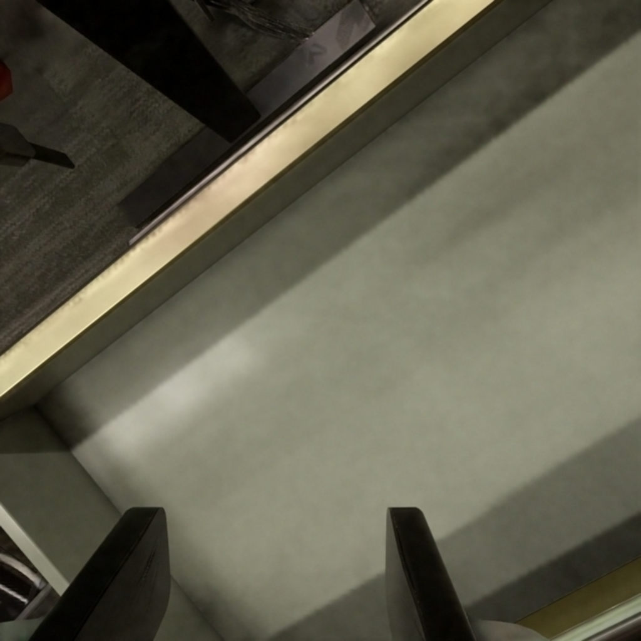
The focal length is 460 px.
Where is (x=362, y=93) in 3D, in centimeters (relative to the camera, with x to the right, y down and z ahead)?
(1.7, -9.1, 18.2)

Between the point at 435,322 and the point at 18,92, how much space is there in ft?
3.69

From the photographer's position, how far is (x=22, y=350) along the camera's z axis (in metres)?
0.21

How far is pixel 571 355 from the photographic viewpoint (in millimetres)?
265

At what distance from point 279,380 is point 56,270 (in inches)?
38.01

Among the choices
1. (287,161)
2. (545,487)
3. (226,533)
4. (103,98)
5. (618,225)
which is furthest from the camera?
(103,98)

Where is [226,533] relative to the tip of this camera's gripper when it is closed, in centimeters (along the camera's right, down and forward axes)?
(-5.4, 9.7, 21.1)

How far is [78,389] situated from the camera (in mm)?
298

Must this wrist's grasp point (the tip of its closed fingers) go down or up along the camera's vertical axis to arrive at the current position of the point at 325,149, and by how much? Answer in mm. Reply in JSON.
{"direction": "up", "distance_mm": 121}

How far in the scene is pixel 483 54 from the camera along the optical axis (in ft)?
0.80

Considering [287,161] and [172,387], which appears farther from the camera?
[172,387]

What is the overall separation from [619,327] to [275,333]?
0.20m

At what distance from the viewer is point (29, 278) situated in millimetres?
1051

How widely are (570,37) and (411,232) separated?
0.13m

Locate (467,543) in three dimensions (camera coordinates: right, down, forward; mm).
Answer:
(94, 143, 292)

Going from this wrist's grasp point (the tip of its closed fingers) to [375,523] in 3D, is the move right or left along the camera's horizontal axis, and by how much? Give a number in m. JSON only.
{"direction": "right", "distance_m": 0.045}

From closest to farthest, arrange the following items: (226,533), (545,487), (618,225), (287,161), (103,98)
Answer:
(287,161) → (618,225) → (545,487) → (226,533) → (103,98)

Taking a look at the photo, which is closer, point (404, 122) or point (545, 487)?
point (404, 122)

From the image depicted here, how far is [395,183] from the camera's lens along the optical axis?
0.26 metres

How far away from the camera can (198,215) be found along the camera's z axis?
0.20m

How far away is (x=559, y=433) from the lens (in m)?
0.27

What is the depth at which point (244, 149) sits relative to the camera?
19.9cm

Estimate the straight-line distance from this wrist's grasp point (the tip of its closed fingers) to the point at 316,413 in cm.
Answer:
19.1

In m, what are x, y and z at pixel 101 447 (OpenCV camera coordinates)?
(-0.146, 0.085, 0.304)

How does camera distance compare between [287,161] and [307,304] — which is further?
[307,304]

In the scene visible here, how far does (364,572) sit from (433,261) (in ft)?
0.68

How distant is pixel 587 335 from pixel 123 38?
0.50 m
